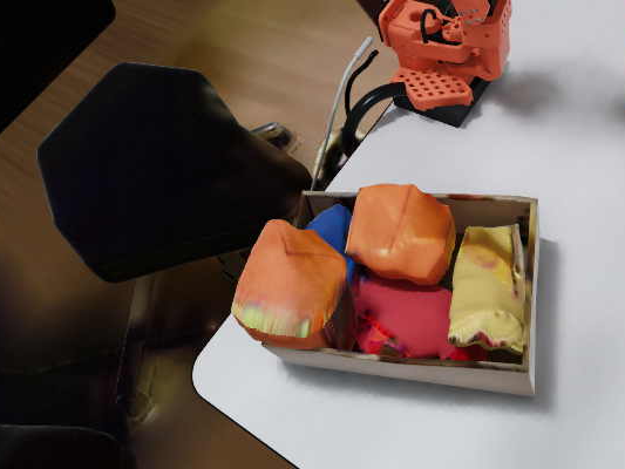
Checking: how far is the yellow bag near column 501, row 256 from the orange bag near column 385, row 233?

9.8 cm

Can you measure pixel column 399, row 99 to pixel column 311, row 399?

32.7 cm

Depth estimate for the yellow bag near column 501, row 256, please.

55.1 cm

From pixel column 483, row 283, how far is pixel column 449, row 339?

5.9 cm

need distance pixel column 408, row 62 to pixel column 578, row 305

30.0 cm

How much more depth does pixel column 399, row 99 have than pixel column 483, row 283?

17.2 cm

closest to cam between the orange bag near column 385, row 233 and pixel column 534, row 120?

the orange bag near column 385, row 233

